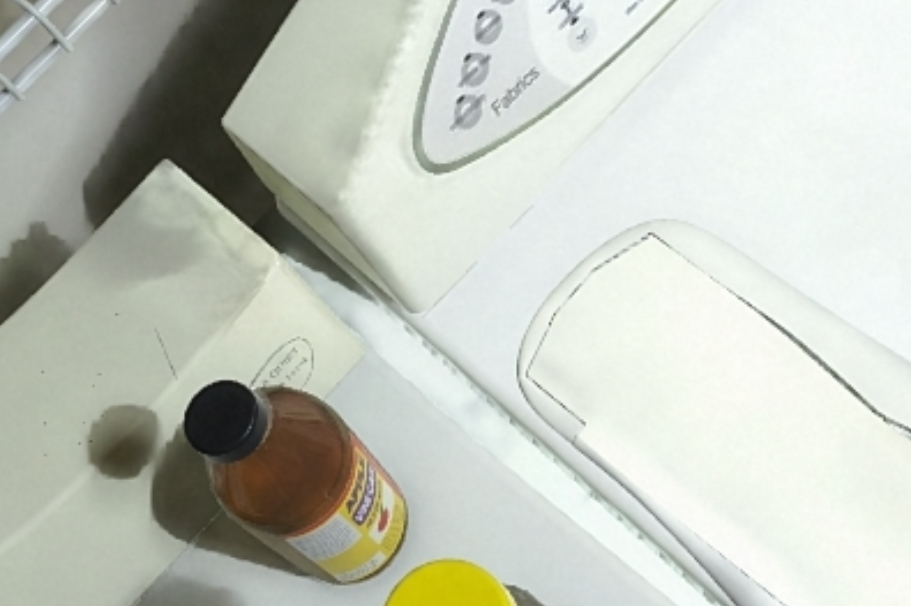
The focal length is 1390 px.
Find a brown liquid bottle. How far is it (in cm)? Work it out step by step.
Location: (333, 514)
Edge pixels: (269, 546), (350, 430)
Size in pixels = sqrt((350 - 269)**2 + (546 - 430)**2) = 141 px
Physical size ~ 6.3 cm
Distance = focal length * physical size / size in pixels = 1390 * 6.3 / 141 = 62.1 cm
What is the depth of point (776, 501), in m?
0.68
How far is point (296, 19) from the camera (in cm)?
73.4
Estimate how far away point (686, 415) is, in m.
0.70
